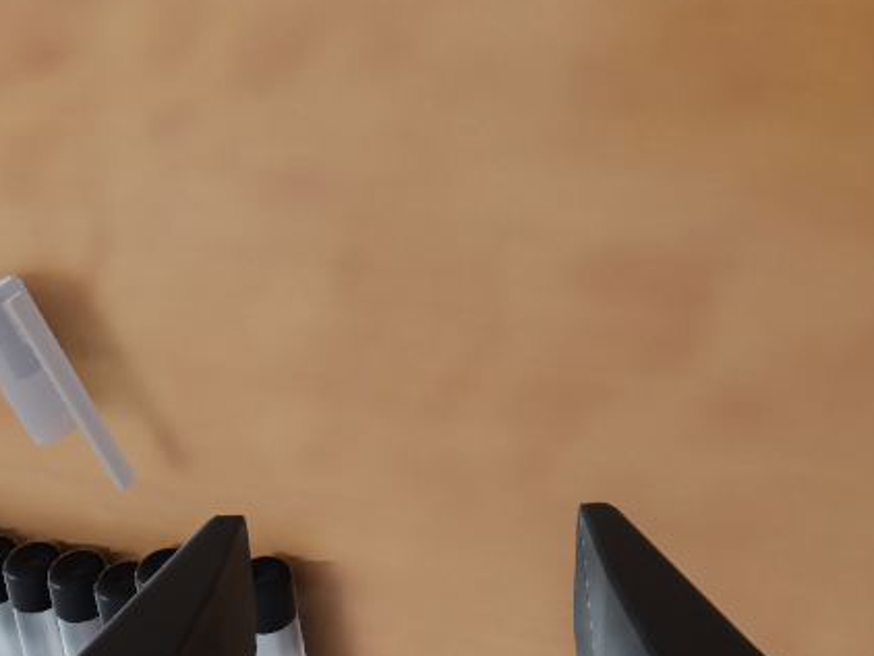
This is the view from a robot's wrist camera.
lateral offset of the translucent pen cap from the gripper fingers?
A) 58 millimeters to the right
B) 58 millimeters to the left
B
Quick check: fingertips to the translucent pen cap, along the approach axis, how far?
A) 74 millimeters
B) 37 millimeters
A
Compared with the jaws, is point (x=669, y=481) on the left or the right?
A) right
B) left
A
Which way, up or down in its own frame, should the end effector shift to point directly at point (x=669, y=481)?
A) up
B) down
B
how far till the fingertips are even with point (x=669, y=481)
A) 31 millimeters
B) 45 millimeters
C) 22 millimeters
B
